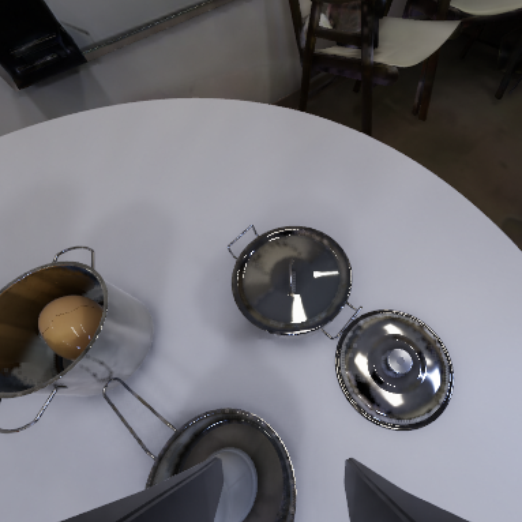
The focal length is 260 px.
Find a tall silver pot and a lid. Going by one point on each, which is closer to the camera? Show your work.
Tall silver pot: pixel (4, 370), depth ≈ 19.1 cm
Lid: pixel (301, 281), depth ≈ 21.3 cm
Comparison: 19.1 < 21.3
Answer: tall silver pot
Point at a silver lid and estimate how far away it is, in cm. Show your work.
Position in the image: (382, 352)
Opposite edges: (394, 310), (394, 430)
Size in pixels = 430 - 310 = 120 px
Physical size ≈ 9.4 cm
Distance = focal length × physical size / size in pixels = 260 × 9.4 / 120 = 20.4 cm
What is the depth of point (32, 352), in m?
0.218
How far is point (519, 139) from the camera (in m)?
1.336
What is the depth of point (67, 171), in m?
0.350
